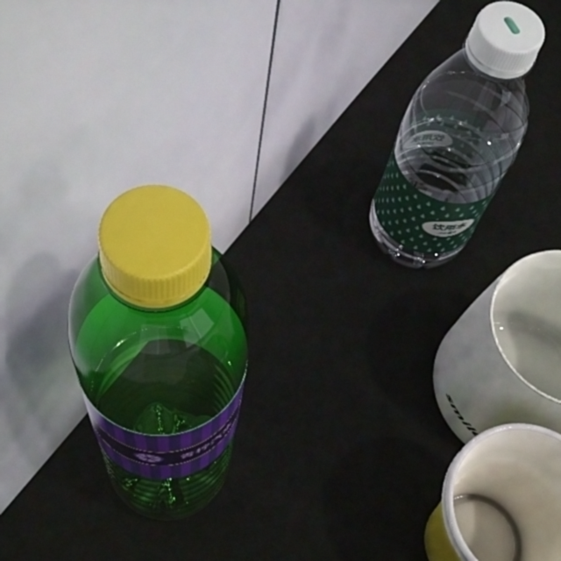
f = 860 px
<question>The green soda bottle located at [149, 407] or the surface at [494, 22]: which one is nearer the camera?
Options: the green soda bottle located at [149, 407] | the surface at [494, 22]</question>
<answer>the green soda bottle located at [149, 407]</answer>
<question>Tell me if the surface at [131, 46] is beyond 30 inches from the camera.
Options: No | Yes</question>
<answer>No</answer>
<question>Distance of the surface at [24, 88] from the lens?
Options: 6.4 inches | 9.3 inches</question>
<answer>9.3 inches</answer>
